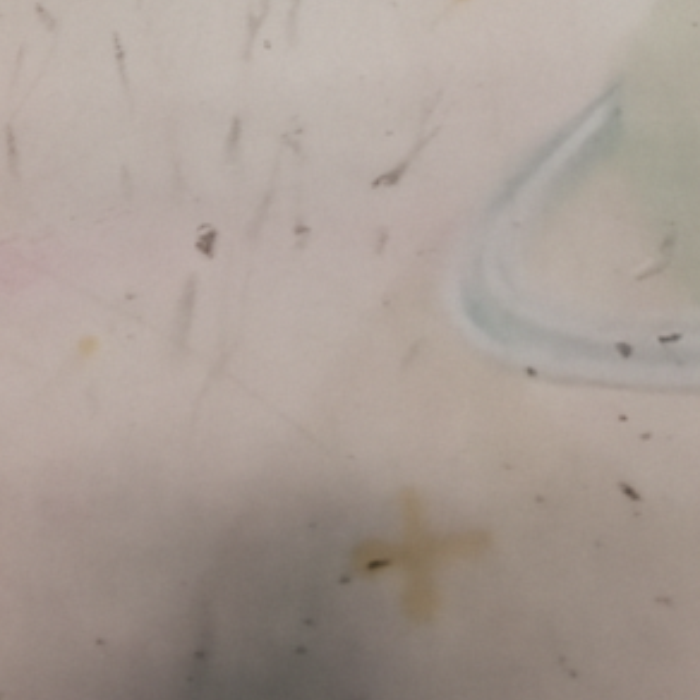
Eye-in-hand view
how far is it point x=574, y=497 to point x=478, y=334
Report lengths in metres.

0.038 meters

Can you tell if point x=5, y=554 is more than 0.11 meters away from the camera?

yes

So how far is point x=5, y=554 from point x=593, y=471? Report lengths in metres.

0.108 meters

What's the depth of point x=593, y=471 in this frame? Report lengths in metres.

0.227 meters

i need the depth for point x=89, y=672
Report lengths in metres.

0.221 meters

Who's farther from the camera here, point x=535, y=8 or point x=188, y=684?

point x=535, y=8

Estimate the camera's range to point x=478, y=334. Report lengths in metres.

0.245 meters

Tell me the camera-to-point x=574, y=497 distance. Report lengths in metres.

0.225 meters

